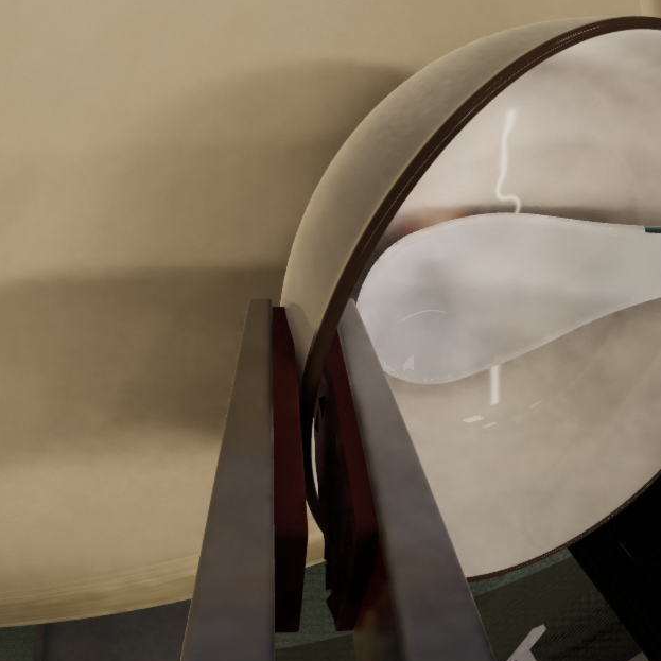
<question>Please determine how far apart the surface at (x=75, y=486) and the white soup spoon at pixel (x=472, y=279) are. Answer in centimetres.</question>
<answer>14.5cm</answer>
<question>Does the white soup spoon at pixel (x=472, y=279) sit beyond the 8cm mark from the camera?</question>
<answer>yes</answer>
<question>From where this photo was taken, how far away is the surface at (x=75, y=486)? Answer in centimetres.</question>
<answer>16.3cm</answer>
<question>How far back from the lens is the surface at (x=508, y=526)? Answer in centimetres.</question>
<answer>12.1cm</answer>
